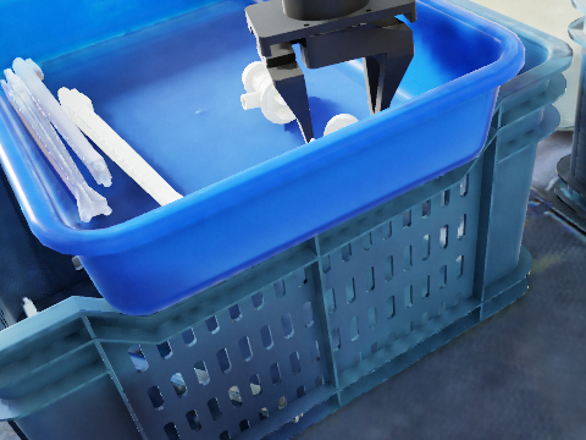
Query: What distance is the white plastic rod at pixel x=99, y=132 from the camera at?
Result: About 55.8 cm
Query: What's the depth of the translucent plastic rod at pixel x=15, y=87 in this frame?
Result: About 61.7 cm
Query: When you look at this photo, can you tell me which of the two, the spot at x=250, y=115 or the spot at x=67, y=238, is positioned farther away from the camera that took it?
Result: The spot at x=250, y=115
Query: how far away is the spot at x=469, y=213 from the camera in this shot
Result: About 60.0 cm
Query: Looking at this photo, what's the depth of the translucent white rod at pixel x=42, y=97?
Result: About 61.3 cm
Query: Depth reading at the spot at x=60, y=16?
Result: About 70.2 cm
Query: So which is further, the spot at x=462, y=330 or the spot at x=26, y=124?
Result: The spot at x=462, y=330
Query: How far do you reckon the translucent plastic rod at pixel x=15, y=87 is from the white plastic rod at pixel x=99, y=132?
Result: About 11.8 cm
